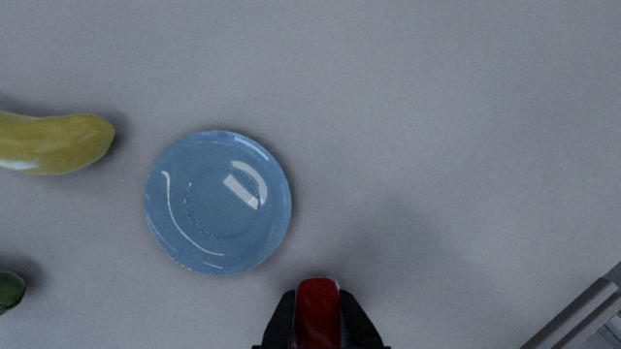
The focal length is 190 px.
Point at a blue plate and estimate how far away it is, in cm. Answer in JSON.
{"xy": [238, 207], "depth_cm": 12.7}
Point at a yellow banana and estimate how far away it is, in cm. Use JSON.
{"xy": [85, 138], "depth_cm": 10.5}
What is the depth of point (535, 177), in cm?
12.9
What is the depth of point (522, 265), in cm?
13.3
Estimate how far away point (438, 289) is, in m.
0.13
